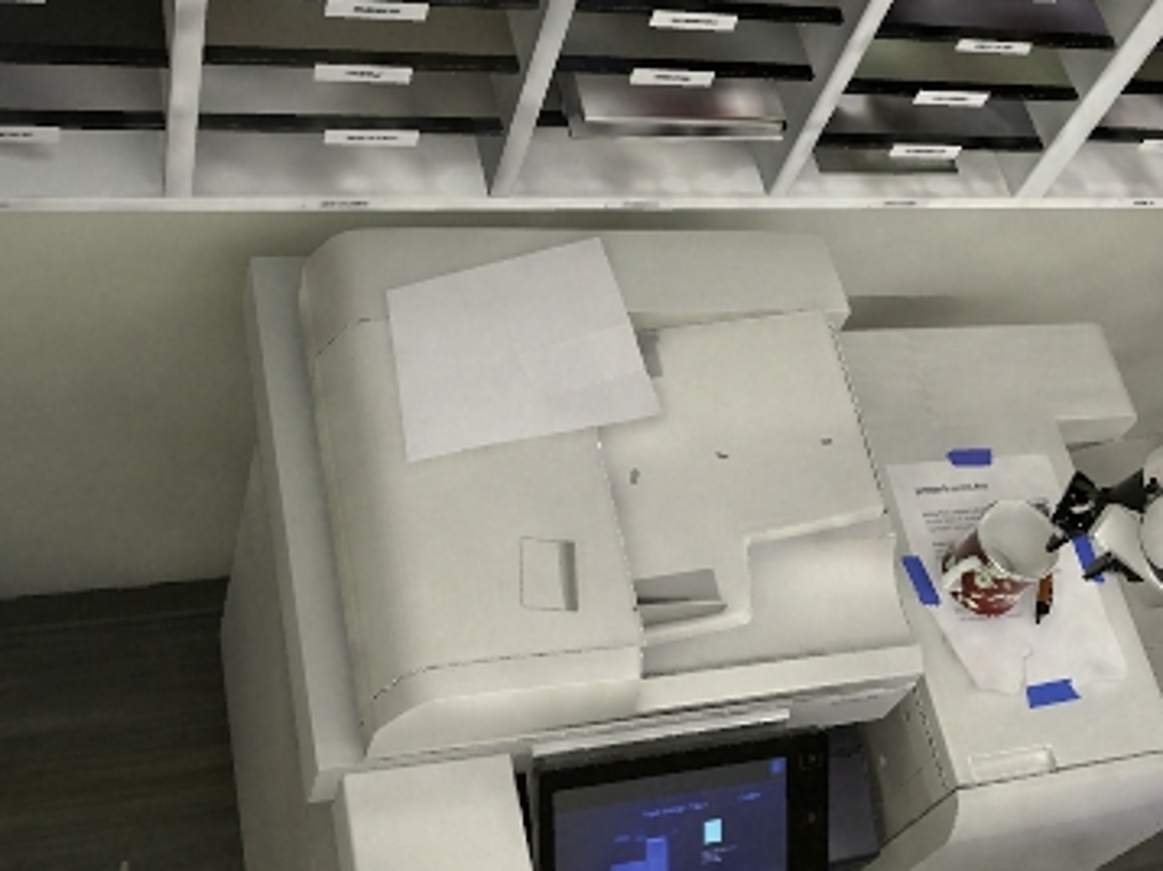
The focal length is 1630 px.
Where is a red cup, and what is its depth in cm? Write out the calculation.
Pixel: (989, 570)
Edges: (958, 601), (1042, 516)
Span in the image = √((1042 − 958)² + (601 − 516)²) = 120 px
Physical span ≈ 12.6 cm
Depth = focal length × physical span ÷ span in the image = 1630 × 12.6 ÷ 120 = 171.2 cm
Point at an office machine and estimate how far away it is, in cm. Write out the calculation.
Pixel: (732, 606)
Edges: (328, 500), (863, 423)
Span in the image = √((863 − 328)² + (500 − 423)²) = 541 px
Physical span ≈ 52.0 cm
Depth = focal length × physical span ÷ span in the image = 1630 × 52.0 ÷ 541 = 156.7 cm
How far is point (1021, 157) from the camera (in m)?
1.481
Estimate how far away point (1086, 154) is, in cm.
156.7
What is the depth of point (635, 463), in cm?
155.1
